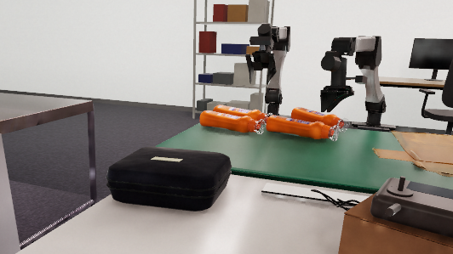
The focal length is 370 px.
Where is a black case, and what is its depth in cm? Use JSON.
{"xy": [177, 175], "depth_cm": 86.0}
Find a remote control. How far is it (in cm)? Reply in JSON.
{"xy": [392, 196], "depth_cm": 60.5}
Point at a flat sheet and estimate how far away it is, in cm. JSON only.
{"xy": [428, 151], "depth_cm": 138.2}
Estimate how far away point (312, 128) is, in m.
1.501
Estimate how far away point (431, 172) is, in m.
1.162
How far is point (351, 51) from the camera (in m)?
1.403
